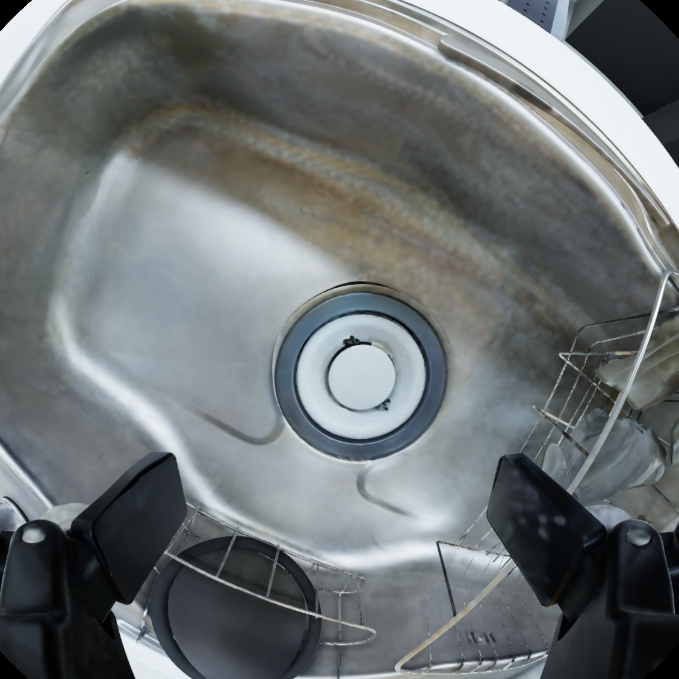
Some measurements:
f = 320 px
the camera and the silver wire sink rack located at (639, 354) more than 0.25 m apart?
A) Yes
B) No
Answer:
B
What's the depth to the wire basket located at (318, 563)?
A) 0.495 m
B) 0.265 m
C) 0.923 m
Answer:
B
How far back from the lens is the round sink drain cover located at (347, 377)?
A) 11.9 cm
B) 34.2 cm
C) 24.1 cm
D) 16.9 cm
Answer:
B
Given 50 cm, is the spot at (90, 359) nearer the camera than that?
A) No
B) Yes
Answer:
B
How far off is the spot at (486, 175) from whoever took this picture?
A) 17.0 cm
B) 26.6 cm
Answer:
A
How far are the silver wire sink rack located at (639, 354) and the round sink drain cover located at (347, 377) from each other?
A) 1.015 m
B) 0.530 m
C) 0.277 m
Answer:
C
